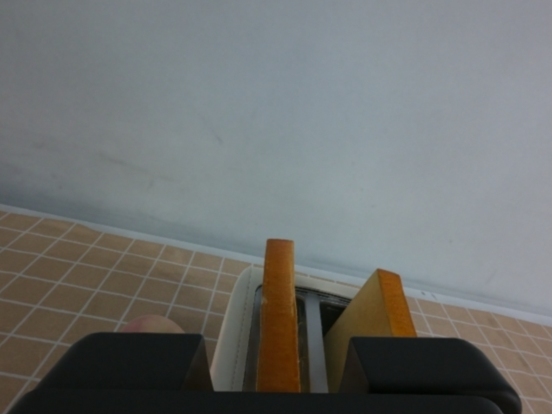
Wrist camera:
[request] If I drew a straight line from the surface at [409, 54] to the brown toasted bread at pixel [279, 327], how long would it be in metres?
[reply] 0.373
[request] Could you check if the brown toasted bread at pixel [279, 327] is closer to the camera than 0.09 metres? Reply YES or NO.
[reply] NO.
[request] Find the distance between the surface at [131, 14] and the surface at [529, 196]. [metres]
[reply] 0.600
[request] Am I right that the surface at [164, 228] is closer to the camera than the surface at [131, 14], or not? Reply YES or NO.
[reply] NO.
